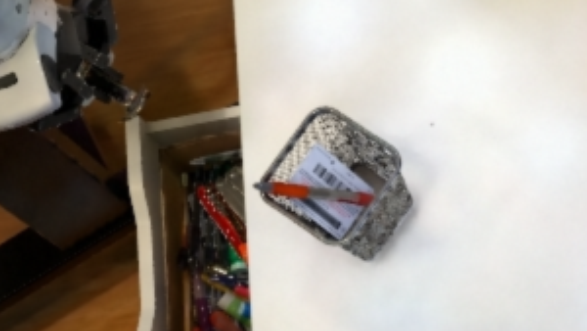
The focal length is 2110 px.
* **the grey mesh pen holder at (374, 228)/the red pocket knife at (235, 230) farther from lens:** The red pocket knife
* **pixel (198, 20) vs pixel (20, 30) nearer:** Pixel (20, 30)
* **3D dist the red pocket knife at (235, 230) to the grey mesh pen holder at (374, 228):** 0.5 meters
